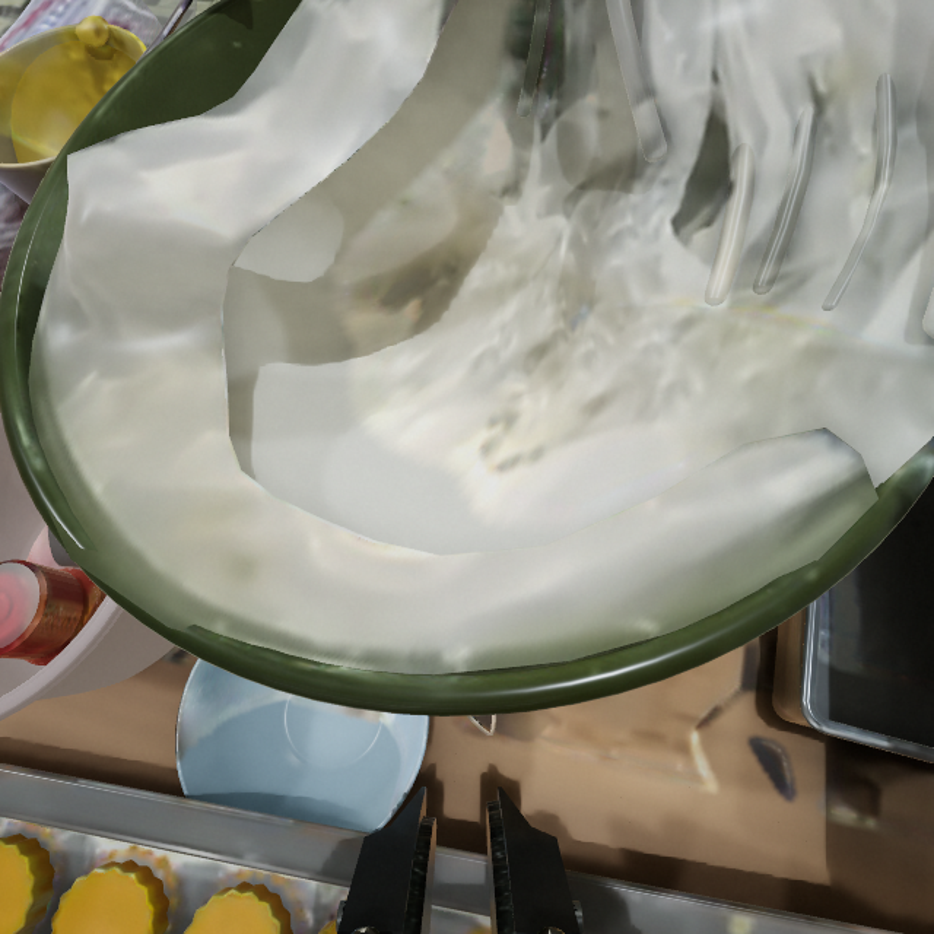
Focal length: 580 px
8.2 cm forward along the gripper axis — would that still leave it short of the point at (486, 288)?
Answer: yes
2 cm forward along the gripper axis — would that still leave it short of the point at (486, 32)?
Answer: yes
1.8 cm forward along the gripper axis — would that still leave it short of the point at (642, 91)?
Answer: no
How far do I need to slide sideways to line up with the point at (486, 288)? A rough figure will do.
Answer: 1 cm to the right
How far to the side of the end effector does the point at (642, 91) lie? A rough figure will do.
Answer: 5 cm to the right
